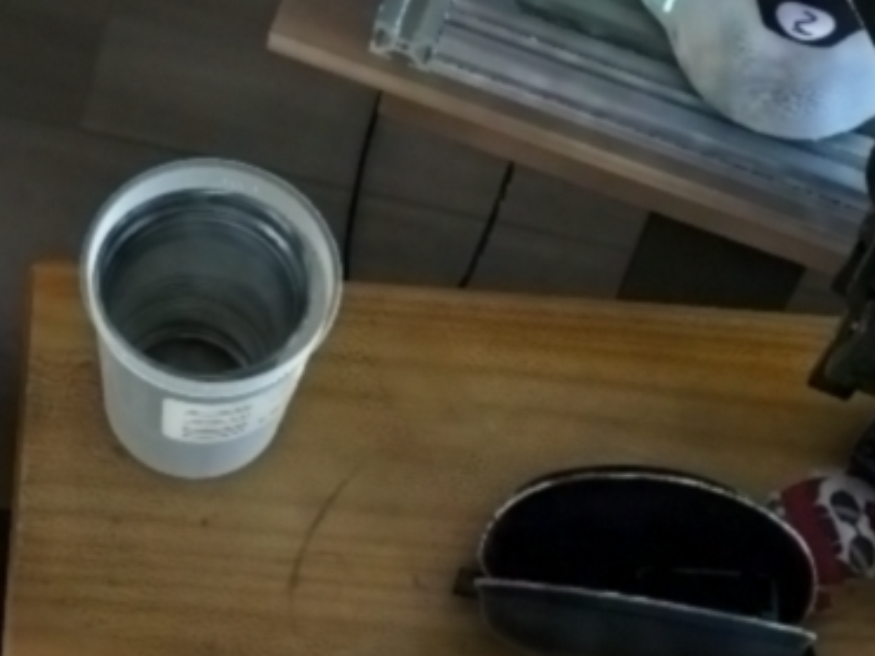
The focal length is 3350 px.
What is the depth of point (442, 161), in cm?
276.7
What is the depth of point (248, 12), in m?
2.788
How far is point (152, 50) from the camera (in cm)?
275.5
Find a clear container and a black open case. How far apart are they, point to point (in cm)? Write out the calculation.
Clear container: at (161, 407), depth ≈ 151.8 cm
Black open case: at (553, 595), depth ≈ 154.4 cm
Offset across the image ≈ 19.7 cm
Depth offset = 154.4 - 151.8 = 2.6 cm
Total distance = sqrt(offset across the image^2 + depth offset^2) = sqrt(19.7^2 + 2.6^2) = 19.9 cm
